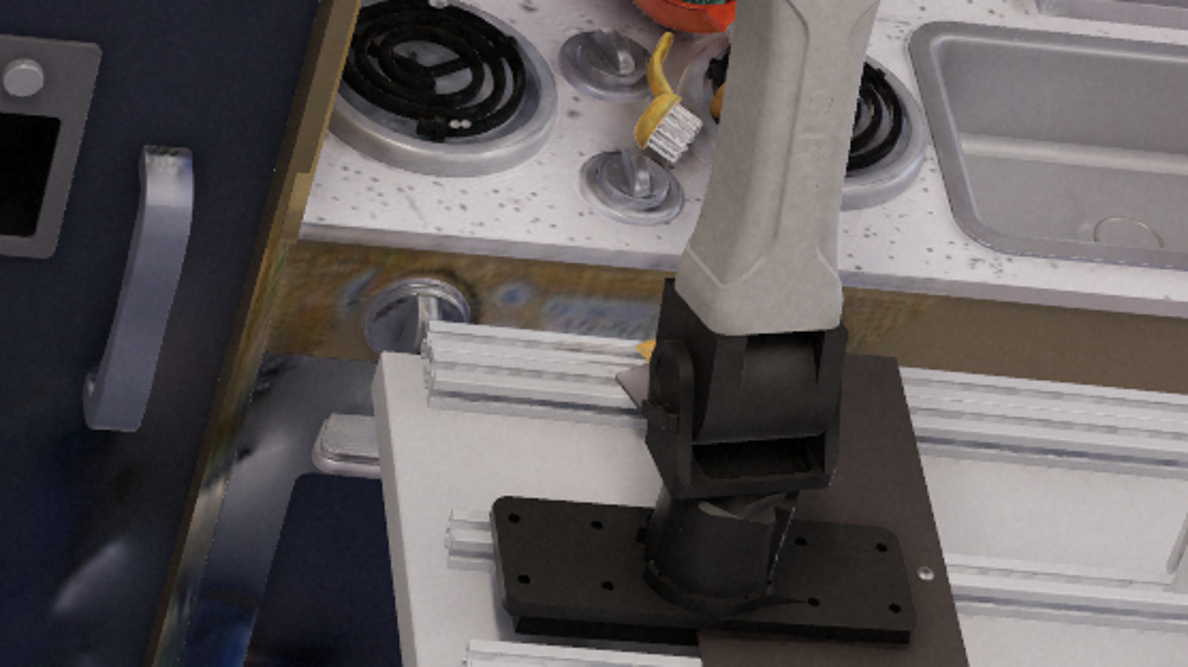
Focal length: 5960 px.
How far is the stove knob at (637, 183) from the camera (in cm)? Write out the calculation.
Physical span: about 3.8 cm
Edge pixels: (604, 158), (662, 202)
Span in pixels = sqrt((662 - 604)^2 + (202 - 158)^2) = 73 px
Depth = focal length * physical span / span in pixels = 5960 * 3.8 / 73 = 310.2 cm
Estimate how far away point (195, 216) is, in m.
2.977
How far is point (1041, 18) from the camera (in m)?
3.255
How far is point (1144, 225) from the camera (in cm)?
324.5
